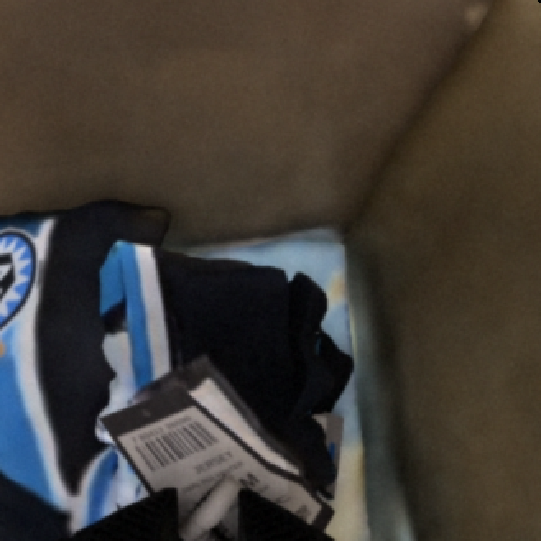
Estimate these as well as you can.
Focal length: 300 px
**Question:** How far away does the surface at 362,446 sit from the point where this was shot? Round it. Reply in plain English.
**Answer:** The surface at 362,446 is at a depth of 0.17 metres.

**Question:** Find the distance between the surface at 375,494 and the camera. Round it. Reply in plain English.
**Answer:** The distance from the camera to the surface at 375,494 is 0.14 metres.

**Question:** Is the surface at 351,485 further back in the scene than the surface at 23,365? Write 1 for yes and 0 for no.
**Answer:** 1

**Question:** For the log: distance between the surface at 290,152 and the surface at 362,446? Round it. Reply in plain English.
**Answer:** The distance separating the surface at 290,152 and the surface at 362,446 is roughly 0.18 metres.

